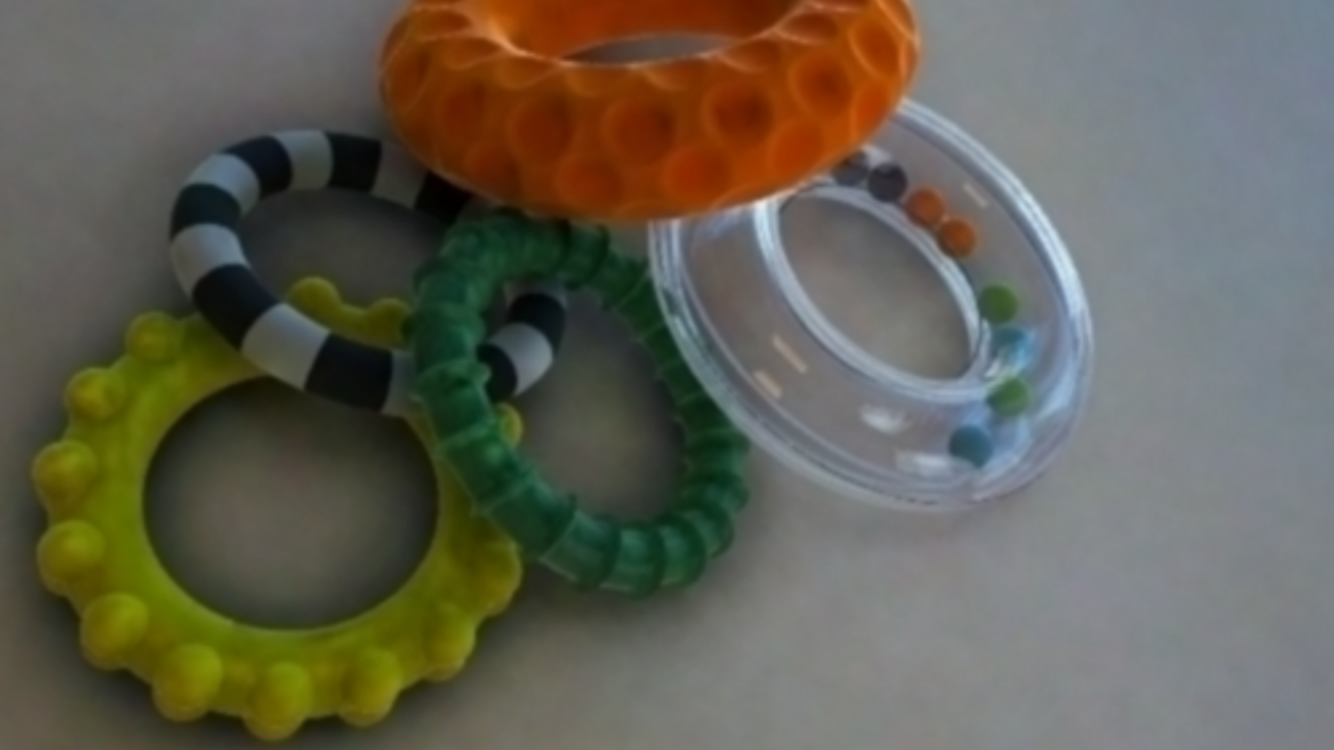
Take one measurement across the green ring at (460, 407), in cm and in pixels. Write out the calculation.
Actual span ≈ 6.0 cm
Edge pixels: (465, 221), (665, 584)
Span in the image = sqrt((665 - 465)^2 + (584 - 221)^2) = 414 px
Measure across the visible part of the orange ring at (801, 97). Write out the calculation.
Actual span ≈ 8.4 cm
Edge pixels: (379, 62), (917, 62)
Span in the image = 917 - 379 = 538 px
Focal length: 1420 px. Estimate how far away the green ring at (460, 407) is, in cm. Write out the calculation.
Depth = focal length * actual span / span in the image = 1420 * 6.0 / 414 = 20.6 cm
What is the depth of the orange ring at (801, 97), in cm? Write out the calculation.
Depth = focal length * actual span / span in the image = 1420 * 8.4 / 538 = 22.2 cm
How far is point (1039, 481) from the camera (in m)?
0.255
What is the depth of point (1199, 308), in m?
0.291
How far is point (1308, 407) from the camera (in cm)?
28.6
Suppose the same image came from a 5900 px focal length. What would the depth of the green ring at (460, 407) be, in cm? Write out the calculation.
Depth = focal length * actual span / span in the image = 5900 * 6.0 / 414 = 85.5 cm
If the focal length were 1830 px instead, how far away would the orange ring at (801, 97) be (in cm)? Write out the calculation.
Depth = focal length * actual span / span in the image = 1830 * 8.4 / 538 = 28.6 cm
